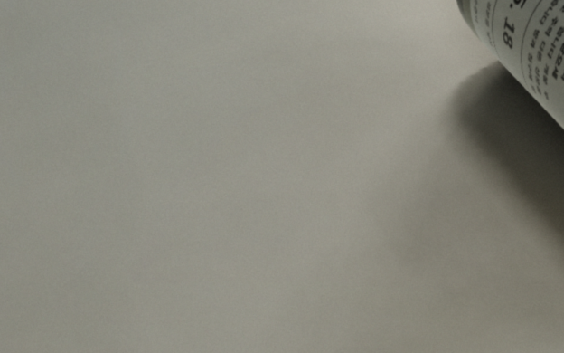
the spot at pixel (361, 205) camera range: 35.0 cm
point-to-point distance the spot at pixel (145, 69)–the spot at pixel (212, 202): 3.8 cm
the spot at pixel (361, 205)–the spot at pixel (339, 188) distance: 0.5 cm
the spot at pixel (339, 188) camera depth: 35.4 cm
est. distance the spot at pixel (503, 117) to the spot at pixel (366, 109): 1.9 cm
